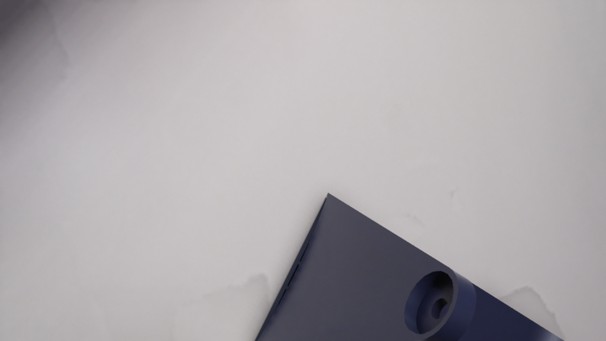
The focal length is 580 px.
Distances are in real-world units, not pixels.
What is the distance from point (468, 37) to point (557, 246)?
0.11 m

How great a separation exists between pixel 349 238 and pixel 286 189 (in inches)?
1.87

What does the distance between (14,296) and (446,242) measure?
17.6 cm

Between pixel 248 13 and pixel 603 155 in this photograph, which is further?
pixel 603 155

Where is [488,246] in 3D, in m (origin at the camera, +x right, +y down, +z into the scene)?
(0.087, 0.036, 0.270)

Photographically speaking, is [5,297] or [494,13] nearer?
[5,297]

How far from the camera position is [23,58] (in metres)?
0.20

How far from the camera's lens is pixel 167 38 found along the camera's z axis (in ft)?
0.72

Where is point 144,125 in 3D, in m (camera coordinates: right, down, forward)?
(-0.059, -0.017, 0.213)

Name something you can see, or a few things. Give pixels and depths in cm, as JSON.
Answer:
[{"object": "panel", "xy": [300, 251], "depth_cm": 22.2}]

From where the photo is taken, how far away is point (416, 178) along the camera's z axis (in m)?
0.26

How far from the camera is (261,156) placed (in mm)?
230

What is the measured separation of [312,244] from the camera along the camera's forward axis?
21.9cm

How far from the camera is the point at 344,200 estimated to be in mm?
243

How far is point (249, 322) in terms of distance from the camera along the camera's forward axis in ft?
0.73

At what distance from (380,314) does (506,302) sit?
0.461 ft

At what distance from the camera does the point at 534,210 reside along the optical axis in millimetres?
283

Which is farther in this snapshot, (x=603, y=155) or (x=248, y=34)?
(x=603, y=155)
